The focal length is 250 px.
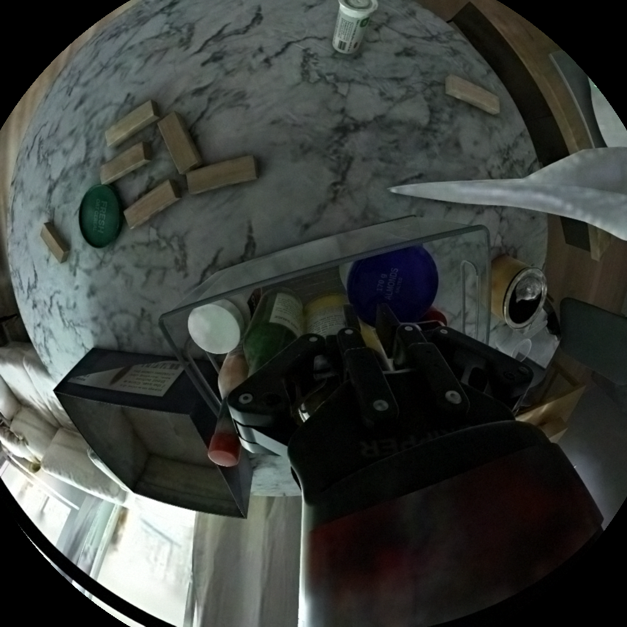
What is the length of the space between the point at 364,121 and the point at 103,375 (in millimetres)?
468

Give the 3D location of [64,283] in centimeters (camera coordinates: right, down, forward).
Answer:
(-41.2, -4.9, 26.6)

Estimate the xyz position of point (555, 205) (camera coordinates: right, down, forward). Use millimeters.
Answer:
(119, -53, 74)

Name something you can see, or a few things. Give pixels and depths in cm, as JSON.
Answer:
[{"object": "green lid", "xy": [101, 206], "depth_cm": 22.2}, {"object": "white pointed sheet", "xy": [542, 191], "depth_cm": 6.7}, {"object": "open can", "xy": [530, 291], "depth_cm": 23.8}, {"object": "wooden block", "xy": [139, 159], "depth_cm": 19.7}]

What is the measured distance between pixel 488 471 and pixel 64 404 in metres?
0.475

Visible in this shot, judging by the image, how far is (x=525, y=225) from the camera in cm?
25.3

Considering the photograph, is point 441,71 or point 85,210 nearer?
point 441,71

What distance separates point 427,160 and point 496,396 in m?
0.258

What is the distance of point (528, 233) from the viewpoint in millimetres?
258

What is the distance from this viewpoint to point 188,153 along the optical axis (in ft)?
0.662

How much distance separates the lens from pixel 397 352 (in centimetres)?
12.9

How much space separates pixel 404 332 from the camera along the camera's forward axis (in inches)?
4.76

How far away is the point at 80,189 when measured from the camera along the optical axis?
0.690ft

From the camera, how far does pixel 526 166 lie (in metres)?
0.216

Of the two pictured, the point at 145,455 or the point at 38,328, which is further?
the point at 145,455

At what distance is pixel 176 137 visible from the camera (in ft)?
0.630

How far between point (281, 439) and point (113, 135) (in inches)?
14.11
